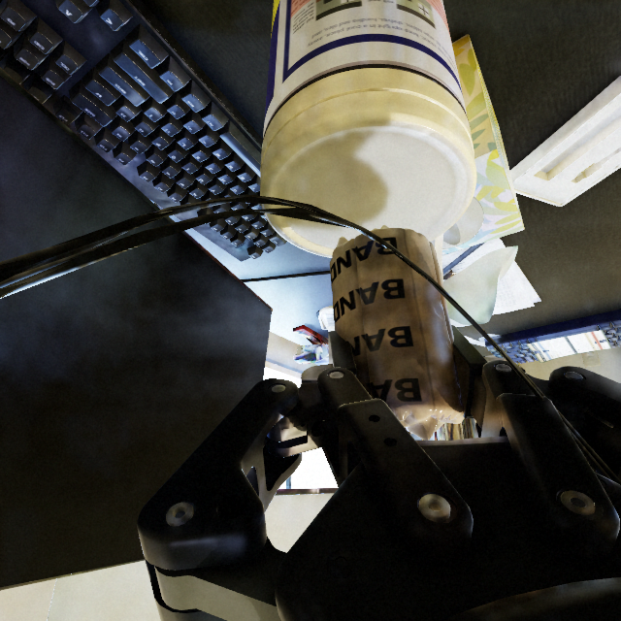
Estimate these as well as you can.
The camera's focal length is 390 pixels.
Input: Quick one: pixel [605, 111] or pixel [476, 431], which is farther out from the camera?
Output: pixel [605, 111]
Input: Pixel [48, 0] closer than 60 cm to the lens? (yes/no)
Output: Yes.
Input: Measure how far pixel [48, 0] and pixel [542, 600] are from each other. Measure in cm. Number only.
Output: 40.3
